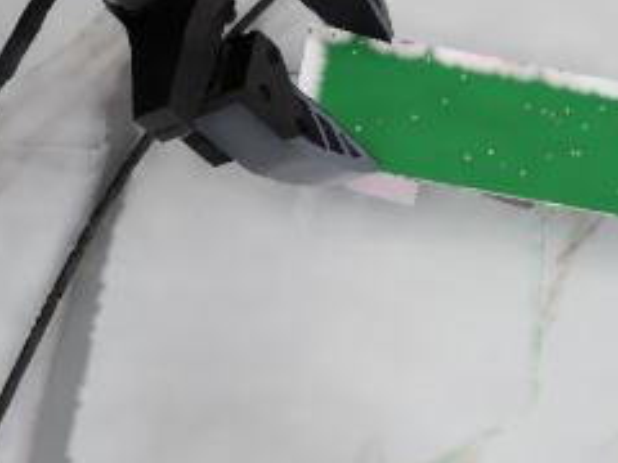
What's the camera depth reading for pixel [374, 178]? No need to be exact. Spell it out.
Answer:
sixty-nine centimetres
What's the spatial distance between pixel [307, 55] and pixel [408, 75]? No need to be exact. Spell it out.
Answer:
four centimetres
I want the one farther from the camera, pixel [307, 55] or pixel [204, 83].
Answer:
pixel [307, 55]
